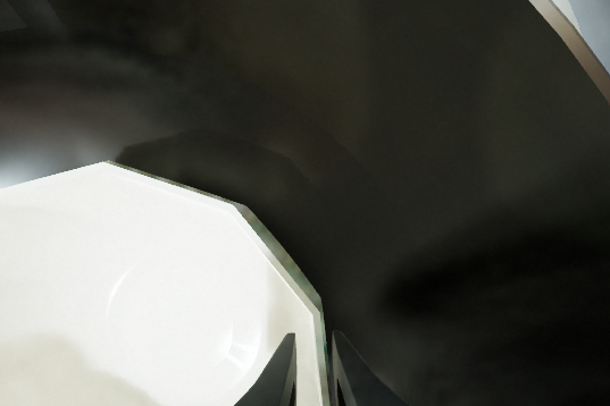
Prompt: How far does the hand need to go straight ahead to be even with pixel (170, 100)? (Unit: centimeters) Roughly is fine. Answer in JSON.
Response: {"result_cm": 4}

Prompt: For a straight-on approach to pixel (292, 125), what lateral and vertical repositioning does the gripper need first? (Unit: centimeters) Roughly is fine. Answer in JSON. Positive means left and down.
Response: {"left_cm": 1, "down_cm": -8}

Prompt: Compute the up-down displacement of pixel (170, 100) from the gripper's pointing axis in the gripper's own frame. (Unit: centimeters) Roughly is fine. Answer in JSON. Use signs: + is down.
Response: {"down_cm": -8}

